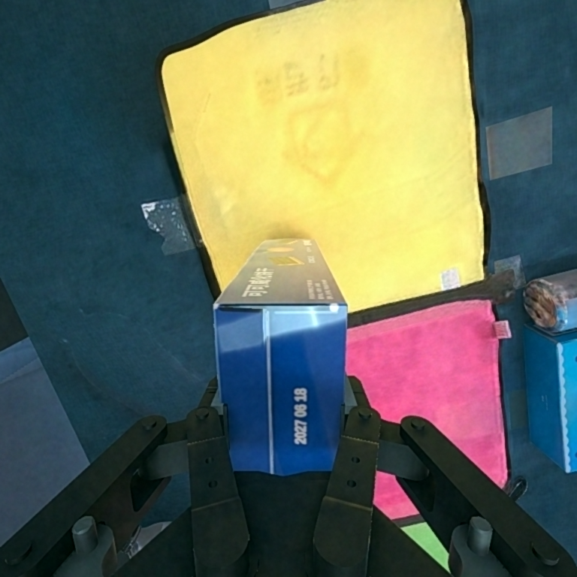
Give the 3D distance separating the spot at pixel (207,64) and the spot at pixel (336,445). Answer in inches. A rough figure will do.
Just about 13 in.

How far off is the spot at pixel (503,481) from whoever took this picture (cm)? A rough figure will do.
Approximately 44 cm.

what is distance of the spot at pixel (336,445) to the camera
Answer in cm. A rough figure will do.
Looks like 14 cm.

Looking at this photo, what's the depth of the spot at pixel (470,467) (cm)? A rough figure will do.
About 10 cm.

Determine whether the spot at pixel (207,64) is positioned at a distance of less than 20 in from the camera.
yes

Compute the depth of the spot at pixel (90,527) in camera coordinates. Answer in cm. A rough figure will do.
It's 8 cm away.

